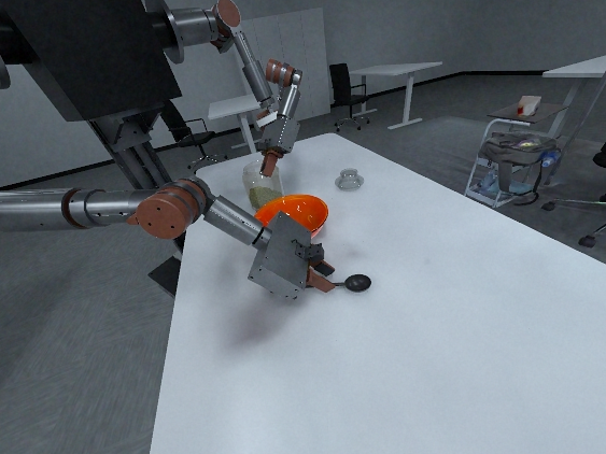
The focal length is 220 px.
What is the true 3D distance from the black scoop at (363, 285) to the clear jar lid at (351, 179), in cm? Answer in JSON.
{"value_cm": 39.3}
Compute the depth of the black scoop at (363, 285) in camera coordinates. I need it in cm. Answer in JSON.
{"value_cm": 43.5}
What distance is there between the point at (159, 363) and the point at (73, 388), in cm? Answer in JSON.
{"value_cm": 44.0}
